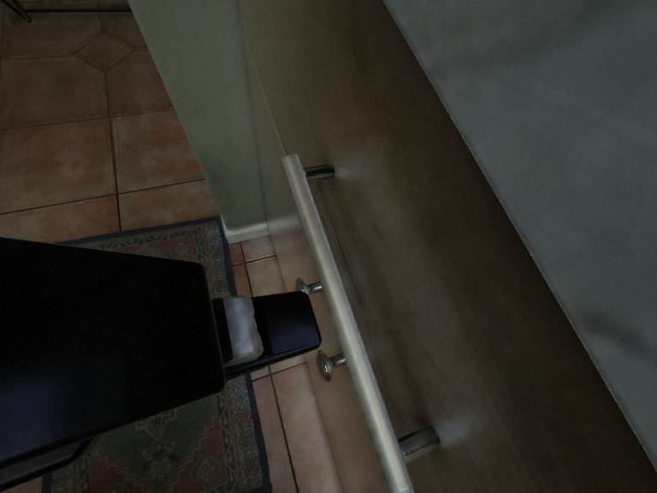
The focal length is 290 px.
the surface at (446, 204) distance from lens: 9.6 cm
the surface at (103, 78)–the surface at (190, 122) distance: 99.5 cm
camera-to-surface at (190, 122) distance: 51.6 cm
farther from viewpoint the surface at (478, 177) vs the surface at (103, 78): The surface at (103, 78)
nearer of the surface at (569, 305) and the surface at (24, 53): The surface at (569, 305)
